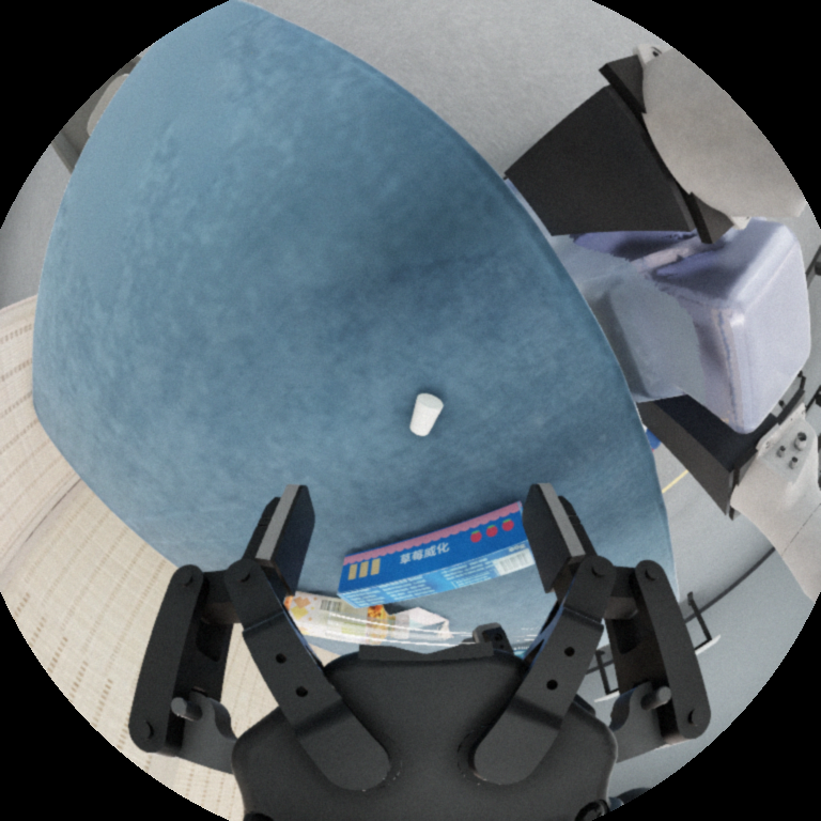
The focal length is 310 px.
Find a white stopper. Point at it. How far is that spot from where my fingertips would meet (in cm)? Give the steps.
Where the fingertips would meet: pixel (419, 494), depth ≈ 11.9 cm
White stopper: pixel (424, 423), depth ≈ 22.4 cm
Forward = object depth − fingertip depth = 22.4 − 11.9 = 10.5 cm
Right of the fingertips ≈ 0.7 cm
Down from the fingertips ≈ -2.3 cm
Distance = √(forward² + right² + down²) = √(10.5² + 0.7² + (-2.3)²) = 10.8 cm
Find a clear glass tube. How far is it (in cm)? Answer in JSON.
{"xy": [412, 640], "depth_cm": 16.9}
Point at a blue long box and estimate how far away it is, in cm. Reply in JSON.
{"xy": [406, 573], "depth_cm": 27.2}
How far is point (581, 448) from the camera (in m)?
0.25
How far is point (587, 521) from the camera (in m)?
0.30
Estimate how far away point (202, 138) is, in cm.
13.3
